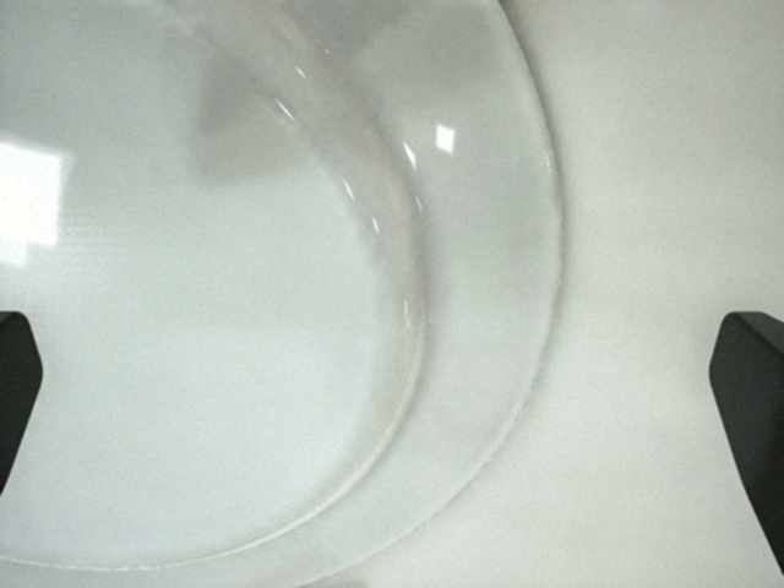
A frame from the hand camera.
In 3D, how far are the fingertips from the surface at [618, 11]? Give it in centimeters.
6.2
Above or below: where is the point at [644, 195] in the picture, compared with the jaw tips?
Above.
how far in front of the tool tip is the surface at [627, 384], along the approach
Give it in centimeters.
3.9
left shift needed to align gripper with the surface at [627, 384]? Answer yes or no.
No.
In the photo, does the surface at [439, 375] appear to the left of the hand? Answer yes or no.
No.
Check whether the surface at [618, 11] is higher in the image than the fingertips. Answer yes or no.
Yes.
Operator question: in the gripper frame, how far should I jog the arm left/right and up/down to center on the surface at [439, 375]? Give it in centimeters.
1.1 to the right and 3.0 down
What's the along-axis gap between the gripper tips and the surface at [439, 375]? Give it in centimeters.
3.3
